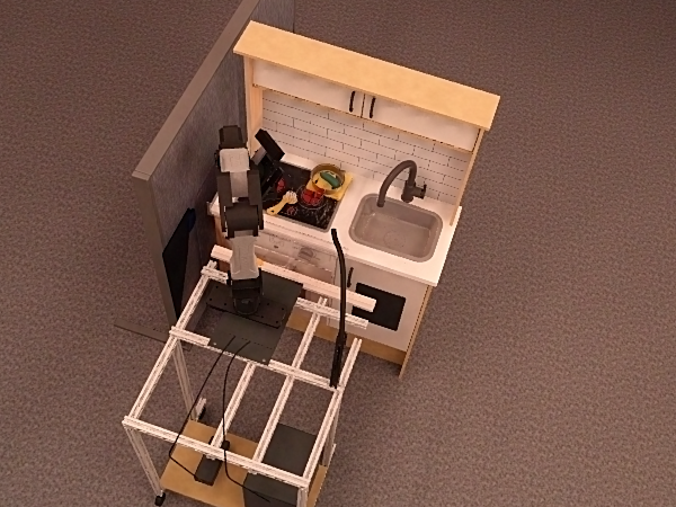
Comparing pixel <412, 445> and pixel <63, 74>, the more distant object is pixel <63, 74>.
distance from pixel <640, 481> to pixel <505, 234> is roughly 1.04 metres
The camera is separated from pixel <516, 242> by 2.95 metres.
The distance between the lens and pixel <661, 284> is 2.89 metres.
